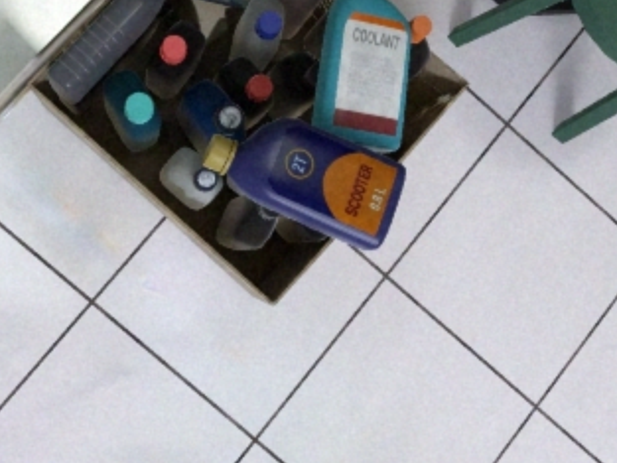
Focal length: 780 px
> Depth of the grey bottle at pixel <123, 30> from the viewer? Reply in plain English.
In this image, the depth of the grey bottle at pixel <123, 30> is roughly 90.2 centimetres.
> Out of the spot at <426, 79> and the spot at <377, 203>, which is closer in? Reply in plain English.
For the spot at <426, 79> versus the spot at <377, 203>, closer to the camera is the spot at <377, 203>.
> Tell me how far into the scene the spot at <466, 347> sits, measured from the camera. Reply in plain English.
The estimated depth of the spot at <466, 347> from the camera is 120.5 centimetres.
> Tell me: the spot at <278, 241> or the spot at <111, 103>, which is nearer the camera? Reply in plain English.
Between the spot at <278, 241> and the spot at <111, 103>, the one that comes first in depth is the spot at <111, 103>.
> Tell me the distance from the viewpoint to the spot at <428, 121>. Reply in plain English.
From the lens, the spot at <428, 121> is about 104.6 centimetres away.
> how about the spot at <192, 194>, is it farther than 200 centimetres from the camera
no
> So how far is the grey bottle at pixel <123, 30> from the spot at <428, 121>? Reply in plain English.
Measured in 3D, the distance from the grey bottle at pixel <123, 30> to the spot at <428, 121> is 41.7 centimetres.
